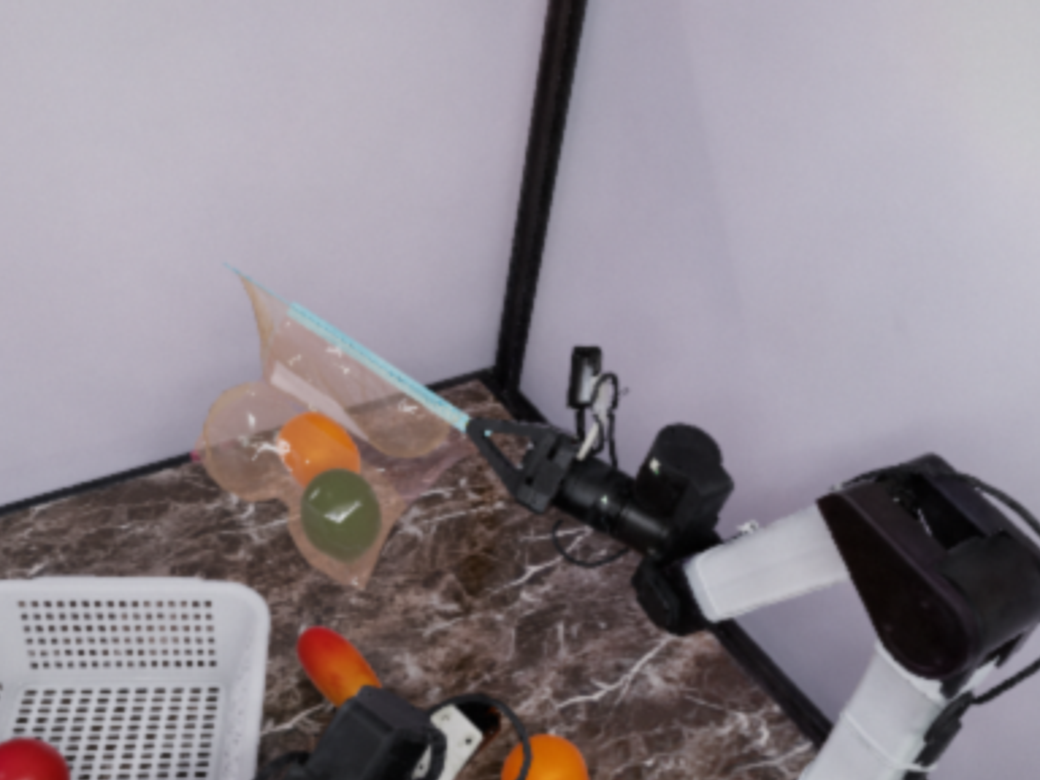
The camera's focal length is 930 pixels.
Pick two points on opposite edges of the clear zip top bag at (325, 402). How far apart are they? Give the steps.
True size ≈ 16.9 cm
Endpoints: (261, 500), (363, 347)
Size in the image = sqrt((363 - 261)^2 + (500 - 347)^2) = 184 px
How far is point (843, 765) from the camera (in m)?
0.659
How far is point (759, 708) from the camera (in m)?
0.959
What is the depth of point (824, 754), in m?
0.673
